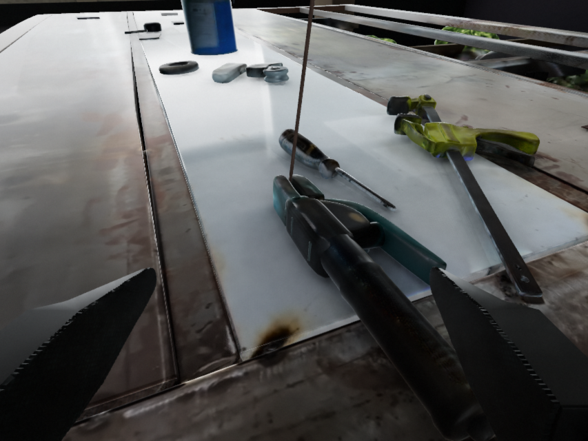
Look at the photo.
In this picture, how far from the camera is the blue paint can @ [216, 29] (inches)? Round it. 46 inches
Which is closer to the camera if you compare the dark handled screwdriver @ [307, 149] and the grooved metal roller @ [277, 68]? The dark handled screwdriver
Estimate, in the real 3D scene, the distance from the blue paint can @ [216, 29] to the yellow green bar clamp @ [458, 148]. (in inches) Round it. 39 inches
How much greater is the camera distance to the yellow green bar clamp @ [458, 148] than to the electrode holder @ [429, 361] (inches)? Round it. 11 inches
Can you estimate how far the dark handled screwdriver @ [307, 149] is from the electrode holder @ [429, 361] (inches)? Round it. 13 inches
